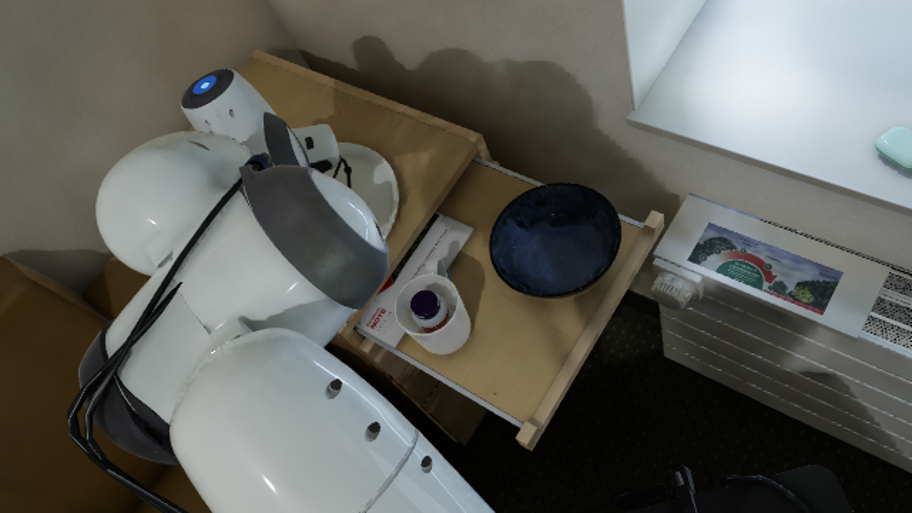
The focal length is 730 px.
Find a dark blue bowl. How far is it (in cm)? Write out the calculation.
Pixel: (555, 235)
Edges: (489, 241), (620, 241)
Size in pixels = 620 - 489 = 131 px
Actual size ≈ 18.6 cm
Depth = focal length · actual size / size in pixels = 730 · 18.6 / 131 = 103.6 cm
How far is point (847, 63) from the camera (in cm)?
101.3
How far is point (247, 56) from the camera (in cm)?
147.0
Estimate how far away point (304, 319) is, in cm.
43.8
